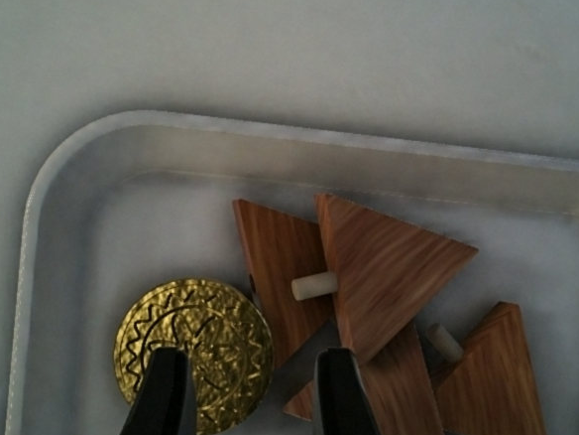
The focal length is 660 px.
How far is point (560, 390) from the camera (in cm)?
19.3
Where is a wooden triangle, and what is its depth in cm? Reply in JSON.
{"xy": [379, 254], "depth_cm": 15.9}
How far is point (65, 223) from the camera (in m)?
0.153
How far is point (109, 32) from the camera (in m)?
0.166
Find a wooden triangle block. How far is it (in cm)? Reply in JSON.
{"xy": [468, 402], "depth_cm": 17.5}
